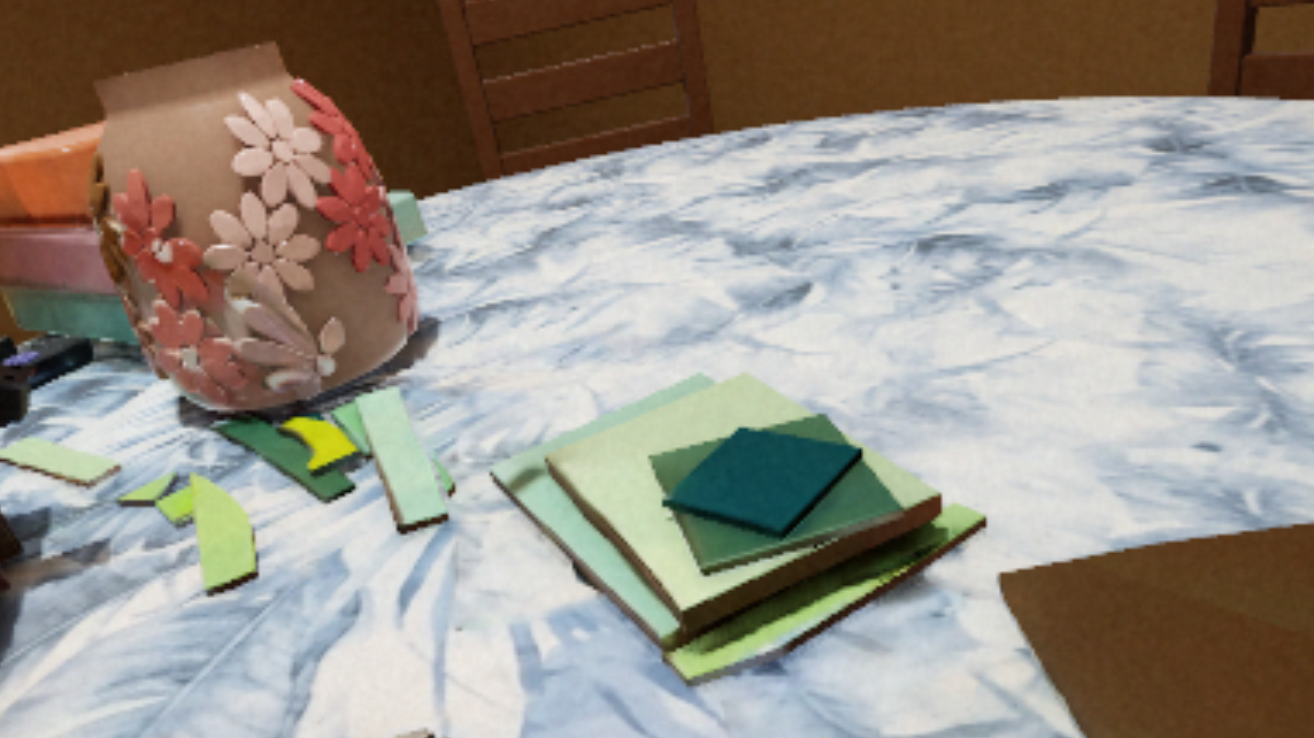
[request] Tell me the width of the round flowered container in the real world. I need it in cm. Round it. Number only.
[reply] 16
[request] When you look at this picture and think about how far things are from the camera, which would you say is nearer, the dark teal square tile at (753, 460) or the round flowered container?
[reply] dark teal square tile
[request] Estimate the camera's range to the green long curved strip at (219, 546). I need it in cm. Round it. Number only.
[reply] 39
